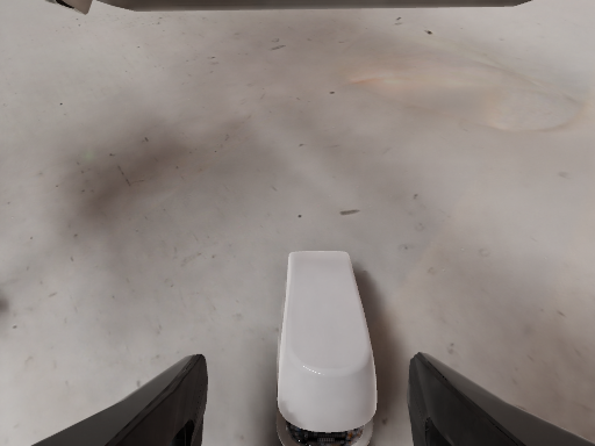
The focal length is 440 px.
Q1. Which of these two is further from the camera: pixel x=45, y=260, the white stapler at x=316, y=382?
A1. Pixel x=45, y=260.

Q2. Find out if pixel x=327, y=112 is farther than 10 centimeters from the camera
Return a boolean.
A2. True

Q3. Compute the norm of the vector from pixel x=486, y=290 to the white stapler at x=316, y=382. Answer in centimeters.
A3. 8.9 centimeters.

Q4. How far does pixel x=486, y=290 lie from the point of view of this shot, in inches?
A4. 6.4 inches.

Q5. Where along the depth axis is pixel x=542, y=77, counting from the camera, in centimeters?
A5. 27.1 centimeters.

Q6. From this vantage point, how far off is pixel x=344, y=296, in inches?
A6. 4.9 inches.

